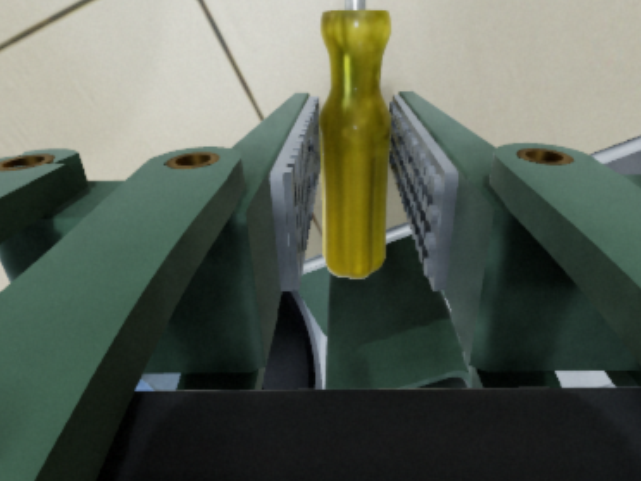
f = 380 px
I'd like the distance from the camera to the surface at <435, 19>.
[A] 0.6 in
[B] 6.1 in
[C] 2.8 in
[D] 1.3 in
B
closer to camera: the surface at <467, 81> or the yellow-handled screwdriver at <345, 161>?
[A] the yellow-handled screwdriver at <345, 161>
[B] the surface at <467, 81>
A
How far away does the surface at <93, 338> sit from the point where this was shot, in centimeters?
2.1 cm
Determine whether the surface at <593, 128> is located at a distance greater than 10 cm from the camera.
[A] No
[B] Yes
B
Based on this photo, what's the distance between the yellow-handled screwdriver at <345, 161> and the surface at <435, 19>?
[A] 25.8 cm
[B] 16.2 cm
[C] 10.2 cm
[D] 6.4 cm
C
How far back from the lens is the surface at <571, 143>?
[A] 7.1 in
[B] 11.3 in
A
